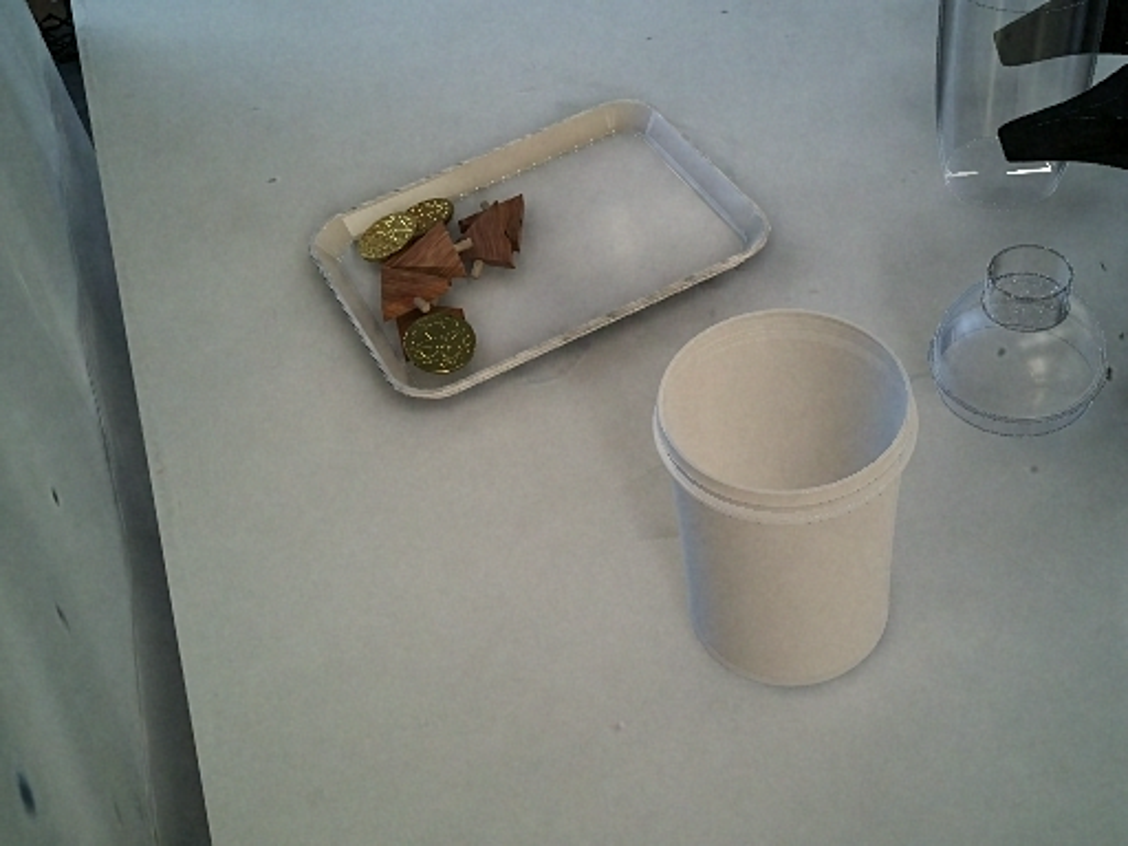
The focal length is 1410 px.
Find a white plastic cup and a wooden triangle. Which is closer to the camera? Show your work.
White plastic cup: at (818, 457), depth: about 63.4 cm
Wooden triangle: at (408, 296), depth: about 79.3 cm
Comparison: 63.4 < 79.3
Closer: white plastic cup
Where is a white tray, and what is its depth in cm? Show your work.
Location: (640, 181)
Endpoints: (352, 323), (711, 160)
Size in the image = sqrt((711 - 352)^2 + (323 - 160)^2) = 394 px
True size: about 23.7 cm
Distance from the camera = focal length * true size / size in the image = 1410 * 23.7 / 394 = 84.8 cm
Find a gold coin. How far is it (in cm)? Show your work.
Location: (386, 239)
Endpoints: (364, 259), (410, 213)
Size in the image = sqrt((410 - 364)^2 + (259 - 213)^2) = 65 px
True size: about 4.0 cm
Distance from the camera = focal length * true size / size in the image = 1410 * 4.0 / 65 = 86.8 cm
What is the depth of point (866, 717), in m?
0.608
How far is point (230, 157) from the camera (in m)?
0.941
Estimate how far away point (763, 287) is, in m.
0.793
